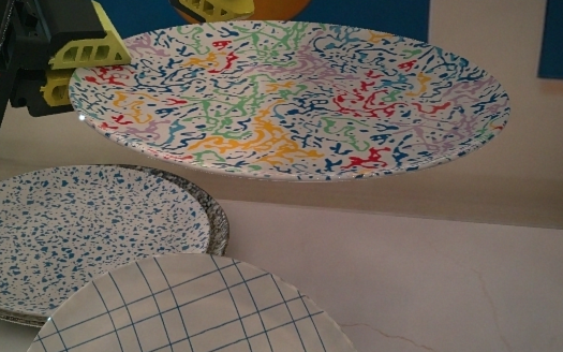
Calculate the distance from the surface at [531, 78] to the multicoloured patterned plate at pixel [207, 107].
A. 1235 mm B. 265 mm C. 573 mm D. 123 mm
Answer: C. 573 mm
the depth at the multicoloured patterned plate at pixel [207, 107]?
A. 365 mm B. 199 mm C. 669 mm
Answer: C. 669 mm
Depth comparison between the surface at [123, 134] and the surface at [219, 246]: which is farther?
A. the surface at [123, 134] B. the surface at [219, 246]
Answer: B. the surface at [219, 246]
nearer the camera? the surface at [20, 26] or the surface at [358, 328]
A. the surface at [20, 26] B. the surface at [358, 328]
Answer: A. the surface at [20, 26]
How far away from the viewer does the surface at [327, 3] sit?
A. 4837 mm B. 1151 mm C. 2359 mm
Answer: B. 1151 mm
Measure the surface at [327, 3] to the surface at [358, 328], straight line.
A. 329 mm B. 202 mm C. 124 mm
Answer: A. 329 mm
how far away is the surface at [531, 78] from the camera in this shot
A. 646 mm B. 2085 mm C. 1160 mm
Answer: C. 1160 mm
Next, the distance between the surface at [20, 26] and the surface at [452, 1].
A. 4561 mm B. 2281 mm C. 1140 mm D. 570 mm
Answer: D. 570 mm
